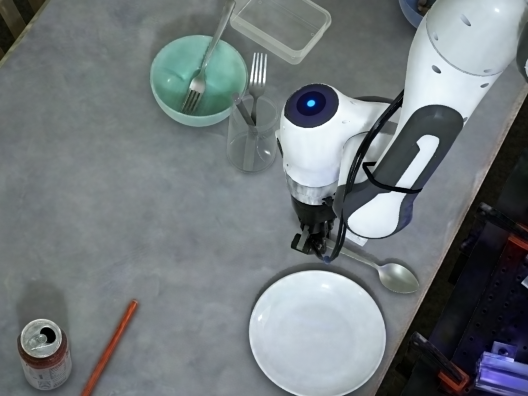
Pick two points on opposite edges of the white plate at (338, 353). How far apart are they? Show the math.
Physical size ~ 19.5 cm
Edge pixels: (249, 333), (385, 333)
Size in the image = 385 - 249 = 136 px
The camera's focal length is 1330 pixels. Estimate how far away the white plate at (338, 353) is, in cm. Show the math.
Depth = focal length * physical size / size in the image = 1330 * 19.5 / 136 = 190.7 cm
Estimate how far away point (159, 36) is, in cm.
214.0
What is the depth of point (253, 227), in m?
1.993
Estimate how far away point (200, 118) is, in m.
1.990
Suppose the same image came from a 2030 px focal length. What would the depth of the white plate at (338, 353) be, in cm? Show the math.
Depth = focal length * physical size / size in the image = 2030 * 19.5 / 136 = 291.1 cm
